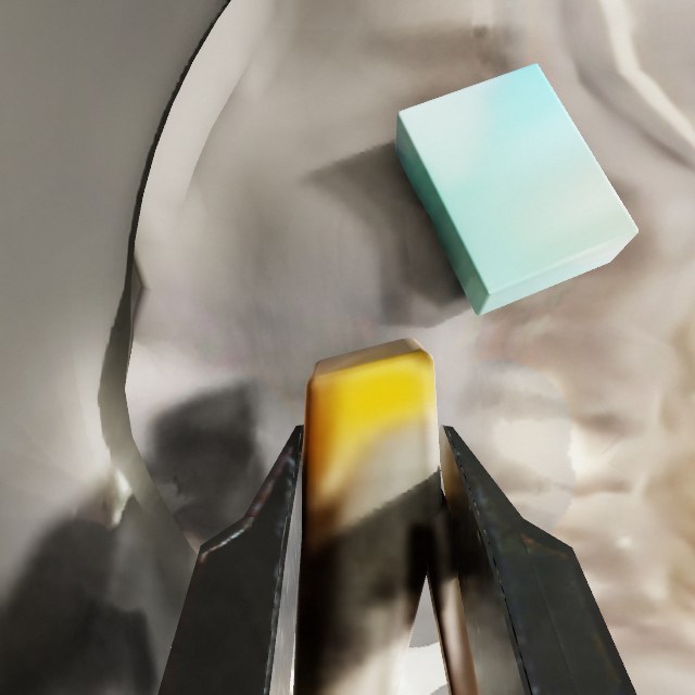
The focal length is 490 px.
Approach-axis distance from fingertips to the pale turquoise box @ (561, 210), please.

0.9 in.

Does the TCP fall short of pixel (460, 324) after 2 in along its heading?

No.

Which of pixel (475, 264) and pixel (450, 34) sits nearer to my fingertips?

Pixel (475, 264).

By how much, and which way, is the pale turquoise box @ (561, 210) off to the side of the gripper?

Right 1.5 in.

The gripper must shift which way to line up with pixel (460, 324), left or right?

Right.

